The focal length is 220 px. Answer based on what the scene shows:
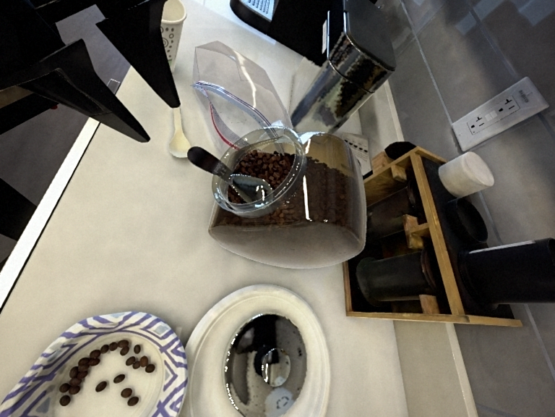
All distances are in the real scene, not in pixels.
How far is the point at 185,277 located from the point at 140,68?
0.257 m

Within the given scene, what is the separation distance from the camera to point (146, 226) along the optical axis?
320 millimetres

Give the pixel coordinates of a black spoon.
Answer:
[259,187]

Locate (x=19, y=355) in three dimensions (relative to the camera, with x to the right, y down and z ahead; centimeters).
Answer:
(-26.7, 15.1, 22.5)

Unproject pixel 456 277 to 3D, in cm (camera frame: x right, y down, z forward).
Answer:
(22.7, 8.8, 27.6)

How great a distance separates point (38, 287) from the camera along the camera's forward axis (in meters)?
0.249

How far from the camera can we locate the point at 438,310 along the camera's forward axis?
293 millimetres

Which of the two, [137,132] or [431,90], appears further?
[431,90]

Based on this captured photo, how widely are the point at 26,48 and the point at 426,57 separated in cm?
72.9

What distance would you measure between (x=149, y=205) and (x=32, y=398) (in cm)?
22.5

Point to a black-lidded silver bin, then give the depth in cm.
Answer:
[348, 48], 36.9 cm

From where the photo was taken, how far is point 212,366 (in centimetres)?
29.0

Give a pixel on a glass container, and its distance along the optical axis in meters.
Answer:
(306, 237), 0.241 meters

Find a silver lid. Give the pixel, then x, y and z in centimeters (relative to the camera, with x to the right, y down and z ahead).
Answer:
[271,389], at (-0.8, 24.4, 29.3)

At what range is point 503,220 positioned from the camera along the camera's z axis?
1.138ft

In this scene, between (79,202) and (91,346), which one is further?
(79,202)

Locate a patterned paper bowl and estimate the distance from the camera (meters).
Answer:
[157, 338], 0.257 meters

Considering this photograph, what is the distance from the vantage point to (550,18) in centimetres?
34.9

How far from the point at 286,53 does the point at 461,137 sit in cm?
52.2

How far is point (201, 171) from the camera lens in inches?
15.39

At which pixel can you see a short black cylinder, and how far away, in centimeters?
[475, 232], 33.4 centimeters

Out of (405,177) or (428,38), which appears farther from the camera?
(428,38)

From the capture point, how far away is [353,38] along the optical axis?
1.187ft
